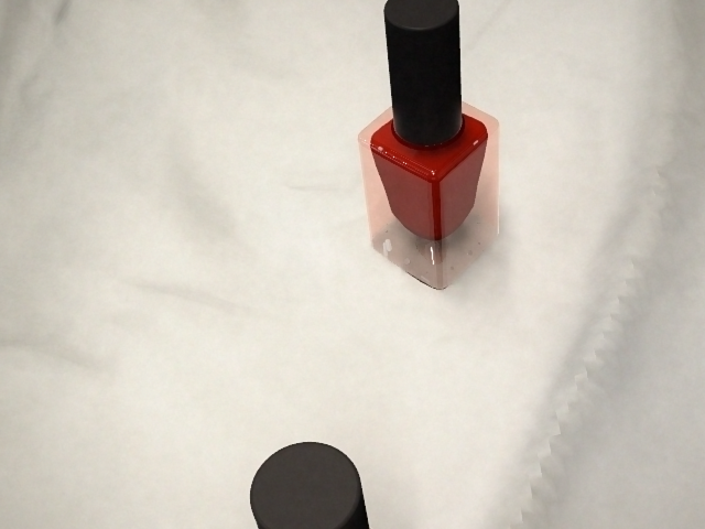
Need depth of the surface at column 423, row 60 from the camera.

Around 231mm

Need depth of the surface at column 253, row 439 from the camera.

Around 248mm

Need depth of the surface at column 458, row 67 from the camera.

Around 239mm

